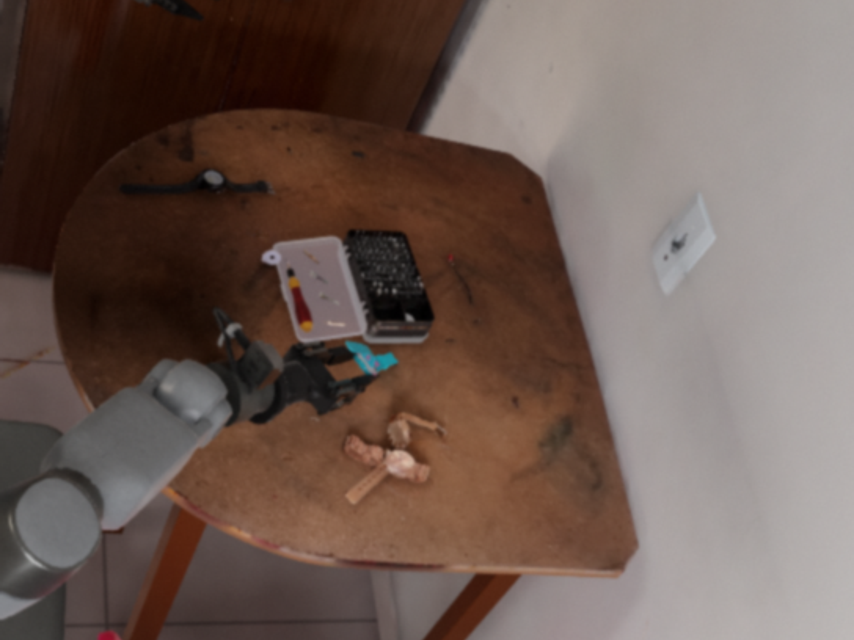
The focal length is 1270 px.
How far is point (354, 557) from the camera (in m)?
1.542
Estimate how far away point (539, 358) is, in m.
1.846
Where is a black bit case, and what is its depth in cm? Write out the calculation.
Location: (358, 270)
Edge pixels: (287, 303), (422, 279)
Span in pixels = √((422 − 287)² + (303 − 279)²) = 137 px
Real span ≈ 18.9 cm
Depth = focal length × real span / span in pixels = 1270 × 18.9 / 137 = 175.2 cm
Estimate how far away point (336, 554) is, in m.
1.534
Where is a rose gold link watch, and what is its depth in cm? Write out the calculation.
Location: (397, 461)
Edge pixels: (346, 441), (427, 475)
Span in pixels = √((427 − 346)² + (475 − 441)²) = 88 px
Real span ≈ 11.0 cm
Depth = focal length × real span / span in pixels = 1270 × 11.0 / 88 = 158.8 cm
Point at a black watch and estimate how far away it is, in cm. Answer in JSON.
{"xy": [206, 178], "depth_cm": 174.8}
